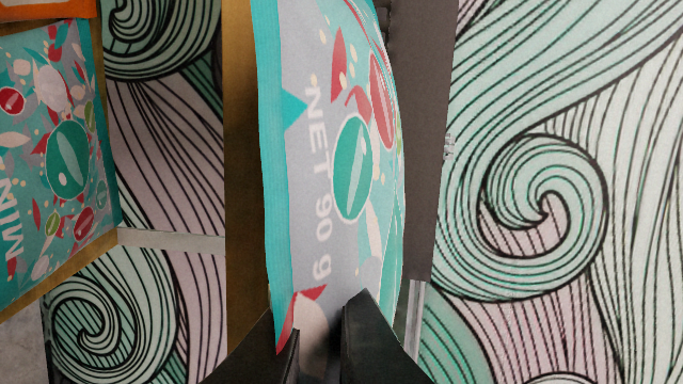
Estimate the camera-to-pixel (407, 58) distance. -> Close to 32.9 cm.
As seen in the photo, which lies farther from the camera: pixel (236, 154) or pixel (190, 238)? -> It would be pixel (190, 238).
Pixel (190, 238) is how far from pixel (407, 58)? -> 18.0 cm or so.
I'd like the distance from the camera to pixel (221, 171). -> 54.0 cm.
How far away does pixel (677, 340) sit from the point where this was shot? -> It's about 50.2 cm away.
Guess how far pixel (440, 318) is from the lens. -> Roughly 53.8 cm from the viewpoint.
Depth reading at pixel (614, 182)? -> Depth: 47.5 cm.
